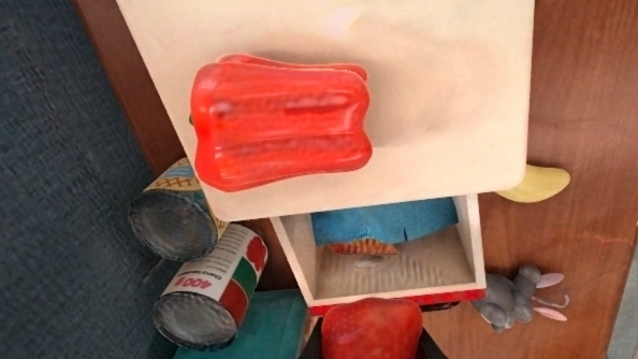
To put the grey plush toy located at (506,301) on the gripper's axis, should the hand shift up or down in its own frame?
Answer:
down
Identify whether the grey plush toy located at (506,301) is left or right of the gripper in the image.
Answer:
right
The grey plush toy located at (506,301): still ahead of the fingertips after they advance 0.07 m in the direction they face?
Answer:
yes
